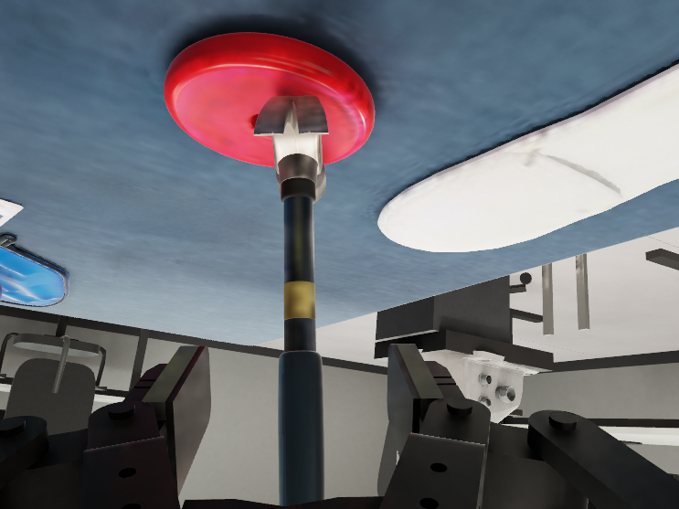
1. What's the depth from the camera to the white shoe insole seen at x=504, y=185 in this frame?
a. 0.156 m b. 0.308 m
b
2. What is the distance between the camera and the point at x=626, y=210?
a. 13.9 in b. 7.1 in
a
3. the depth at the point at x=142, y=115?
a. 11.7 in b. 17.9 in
a
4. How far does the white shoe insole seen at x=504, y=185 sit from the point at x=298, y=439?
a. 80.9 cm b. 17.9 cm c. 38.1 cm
b
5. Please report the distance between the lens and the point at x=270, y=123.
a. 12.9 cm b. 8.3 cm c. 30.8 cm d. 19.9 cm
d
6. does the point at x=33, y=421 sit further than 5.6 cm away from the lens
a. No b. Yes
b
